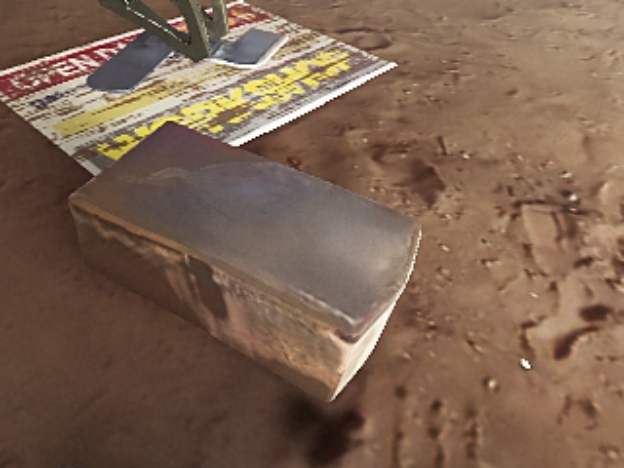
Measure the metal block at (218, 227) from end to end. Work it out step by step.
True size ≈ 23.3 cm
Edges: (107, 167), (387, 319)
Size in pixels = √((387 - 107)² + (319 - 167)²) = 319 px
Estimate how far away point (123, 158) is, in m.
0.451
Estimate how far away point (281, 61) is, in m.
0.769
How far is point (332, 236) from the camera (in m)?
0.396
